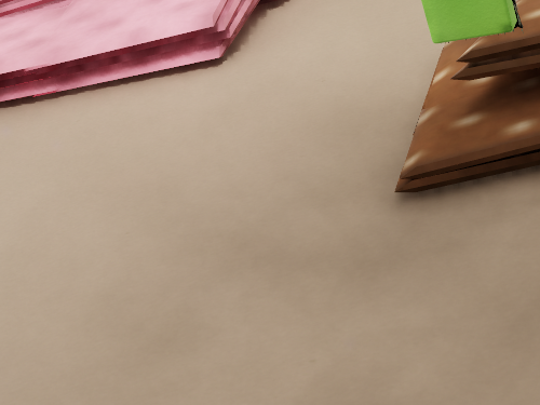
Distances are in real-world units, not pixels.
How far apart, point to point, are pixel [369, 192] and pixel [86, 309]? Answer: Approximately 94 mm.
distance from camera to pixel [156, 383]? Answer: Approximately 474 mm.
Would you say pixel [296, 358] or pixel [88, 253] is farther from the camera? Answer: Pixel [88, 253].
